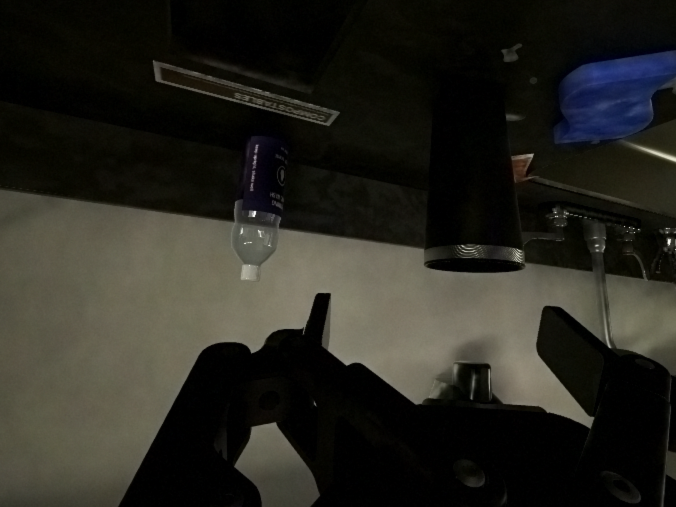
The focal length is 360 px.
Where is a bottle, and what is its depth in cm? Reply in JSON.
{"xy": [249, 230], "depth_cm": 41.6}
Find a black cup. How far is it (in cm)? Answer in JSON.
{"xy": [487, 223], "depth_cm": 29.4}
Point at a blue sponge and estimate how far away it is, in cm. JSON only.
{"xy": [620, 97], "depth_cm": 30.4}
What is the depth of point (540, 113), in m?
0.373
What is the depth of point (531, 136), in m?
0.421
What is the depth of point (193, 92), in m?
0.375
